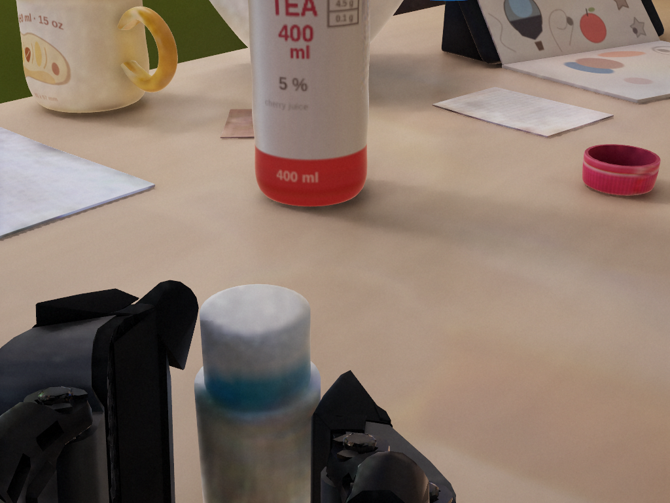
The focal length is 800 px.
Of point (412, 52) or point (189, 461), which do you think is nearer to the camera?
point (189, 461)

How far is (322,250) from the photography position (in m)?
0.382

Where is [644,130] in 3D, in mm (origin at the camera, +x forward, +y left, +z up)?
(560, -216, 84)

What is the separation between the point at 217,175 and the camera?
476 mm

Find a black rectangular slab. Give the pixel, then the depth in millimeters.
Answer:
[472, 42], 761 millimeters

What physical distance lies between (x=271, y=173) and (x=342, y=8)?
0.093 m

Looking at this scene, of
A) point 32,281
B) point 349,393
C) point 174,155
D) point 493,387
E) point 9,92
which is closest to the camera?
point 349,393

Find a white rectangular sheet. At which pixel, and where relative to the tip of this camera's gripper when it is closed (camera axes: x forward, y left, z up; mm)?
(42, 188), offset (277, 148, 70)

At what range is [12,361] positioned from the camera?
0.415 ft

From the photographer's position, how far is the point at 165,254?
1.241 feet

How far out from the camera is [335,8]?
386 mm

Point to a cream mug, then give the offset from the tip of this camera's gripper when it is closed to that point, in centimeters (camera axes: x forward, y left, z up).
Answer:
[78,45], offset (39.1, 16.4, 17.9)

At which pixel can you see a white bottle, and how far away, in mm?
(326, 167), 419 mm

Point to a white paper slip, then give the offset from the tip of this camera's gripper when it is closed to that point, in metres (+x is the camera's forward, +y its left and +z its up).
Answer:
[476,103], offset (0.443, -0.125, 0.148)

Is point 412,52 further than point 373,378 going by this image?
Yes

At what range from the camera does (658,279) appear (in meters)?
0.356

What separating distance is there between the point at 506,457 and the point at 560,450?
0.058ft

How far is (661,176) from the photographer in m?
0.476

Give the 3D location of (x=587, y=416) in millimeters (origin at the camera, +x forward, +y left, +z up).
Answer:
(266, -84, -55)

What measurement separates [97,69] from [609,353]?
42.1 cm

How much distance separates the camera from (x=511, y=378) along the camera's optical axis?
0.286 m

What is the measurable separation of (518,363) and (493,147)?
0.848ft
